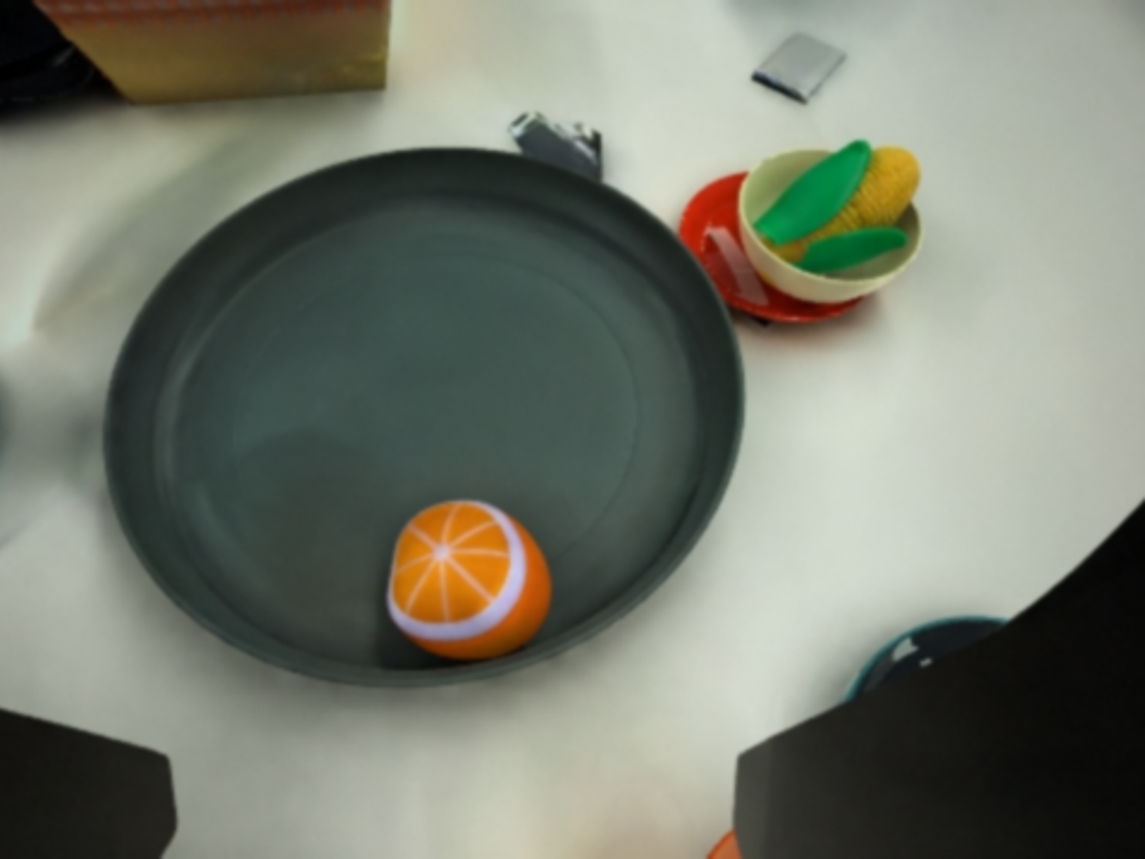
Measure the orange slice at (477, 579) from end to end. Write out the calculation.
Physical span ≈ 5.5 cm
Opposite edges: (389, 579), (551, 579)
Apparent span = 551 − 389 = 162 px
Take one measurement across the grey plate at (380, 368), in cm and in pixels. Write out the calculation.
Physical span ≈ 25.0 cm
Opposite edges: (104, 417), (743, 417)
Apparent span = 743 − 104 = 639 px
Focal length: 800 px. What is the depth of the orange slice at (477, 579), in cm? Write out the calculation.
Distance from the camera = focal length × physical span / apparent span = 800 × 5.5 / 162 = 27.2 cm
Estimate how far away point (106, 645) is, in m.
0.301
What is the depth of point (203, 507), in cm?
32.1
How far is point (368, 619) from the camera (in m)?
0.298
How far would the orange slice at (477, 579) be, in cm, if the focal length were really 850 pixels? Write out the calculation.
Distance from the camera = focal length × physical span / apparent span = 850 × 5.5 / 162 = 28.9 cm
